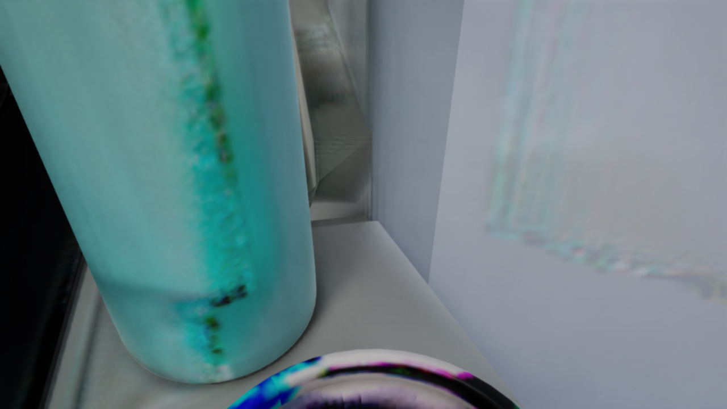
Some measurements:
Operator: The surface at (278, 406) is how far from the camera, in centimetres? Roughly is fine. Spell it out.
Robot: ten centimetres
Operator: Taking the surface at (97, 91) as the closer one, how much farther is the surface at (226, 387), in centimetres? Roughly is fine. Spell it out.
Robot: seven centimetres
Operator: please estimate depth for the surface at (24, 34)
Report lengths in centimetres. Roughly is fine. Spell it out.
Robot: ten centimetres
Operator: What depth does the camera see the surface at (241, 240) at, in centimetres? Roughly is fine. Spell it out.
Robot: fourteen centimetres
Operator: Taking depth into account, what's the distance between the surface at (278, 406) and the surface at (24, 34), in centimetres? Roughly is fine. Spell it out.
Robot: eight centimetres
